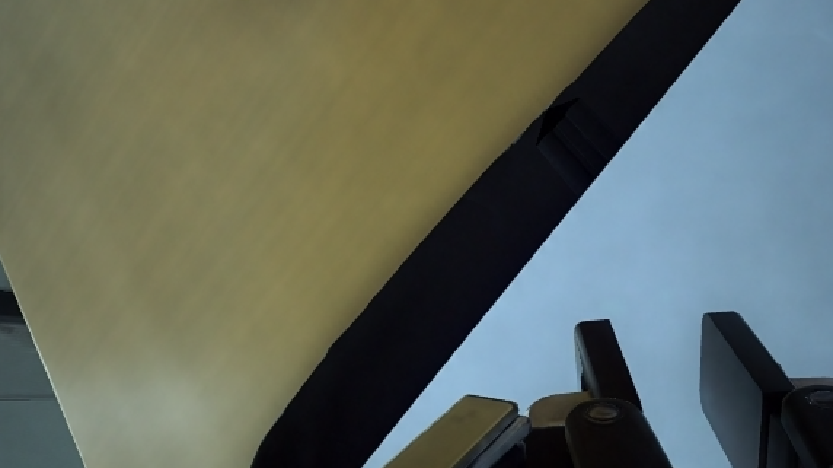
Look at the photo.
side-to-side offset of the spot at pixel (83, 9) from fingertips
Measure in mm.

243 millimetres left

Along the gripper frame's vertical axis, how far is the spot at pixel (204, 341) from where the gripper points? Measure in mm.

70 millimetres down

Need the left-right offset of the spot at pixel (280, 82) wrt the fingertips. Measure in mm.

117 millimetres left

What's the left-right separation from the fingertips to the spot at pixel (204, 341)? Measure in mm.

150 millimetres left

